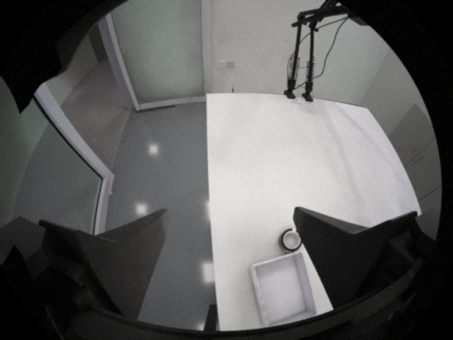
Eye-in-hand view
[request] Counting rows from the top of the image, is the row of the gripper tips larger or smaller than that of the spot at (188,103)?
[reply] Larger.
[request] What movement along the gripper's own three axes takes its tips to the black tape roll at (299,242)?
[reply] 16.5 cm to the right, 18.1 cm down and 17.9 cm forward.
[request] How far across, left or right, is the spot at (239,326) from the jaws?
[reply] 2.5 cm to the right.
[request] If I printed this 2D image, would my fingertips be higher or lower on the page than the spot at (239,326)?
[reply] Higher.
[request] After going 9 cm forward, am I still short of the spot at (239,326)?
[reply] No.
